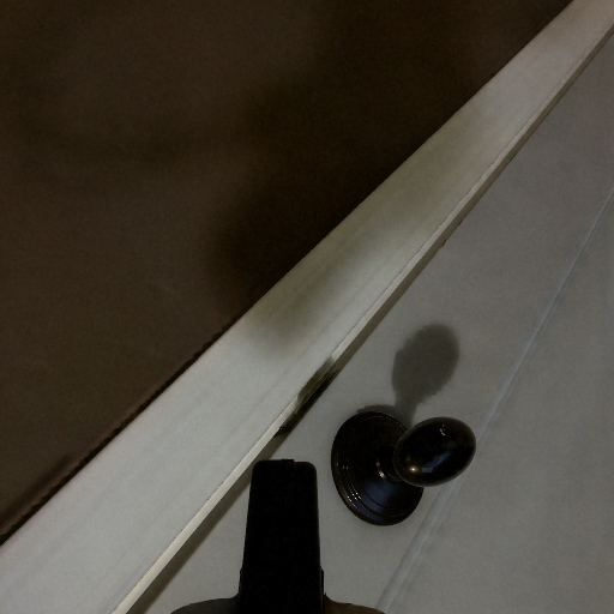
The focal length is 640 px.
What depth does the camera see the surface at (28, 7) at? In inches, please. approximately 14.8 in
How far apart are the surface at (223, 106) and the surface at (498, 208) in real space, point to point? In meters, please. approximately 0.264 m
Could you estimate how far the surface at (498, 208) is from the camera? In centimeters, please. approximately 56.4 cm
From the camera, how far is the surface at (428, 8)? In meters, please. approximately 0.614 m
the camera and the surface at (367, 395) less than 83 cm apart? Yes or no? yes
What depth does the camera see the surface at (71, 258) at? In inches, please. approximately 13.2 in
